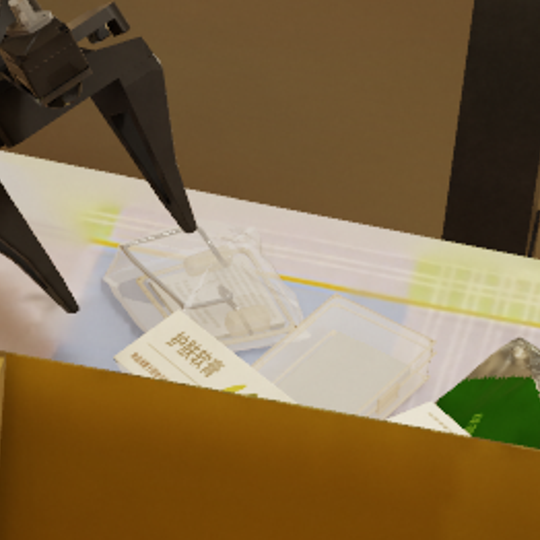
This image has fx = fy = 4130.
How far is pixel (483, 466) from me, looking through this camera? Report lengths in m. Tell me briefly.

The depth is 1.65 m.

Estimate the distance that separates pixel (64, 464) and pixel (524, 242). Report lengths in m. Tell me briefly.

Just about 0.56 m.

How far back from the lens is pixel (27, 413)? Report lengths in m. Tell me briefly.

The camera is 1.67 m from pixel (27, 413).

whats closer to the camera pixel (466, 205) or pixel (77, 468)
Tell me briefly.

Pixel (77, 468) is closer.

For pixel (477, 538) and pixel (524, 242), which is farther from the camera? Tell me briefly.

That would be pixel (524, 242).

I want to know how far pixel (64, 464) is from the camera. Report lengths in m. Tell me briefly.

Maybe 1.69 m.

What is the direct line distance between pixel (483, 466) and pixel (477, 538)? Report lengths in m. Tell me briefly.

Best guess: 0.04 m.

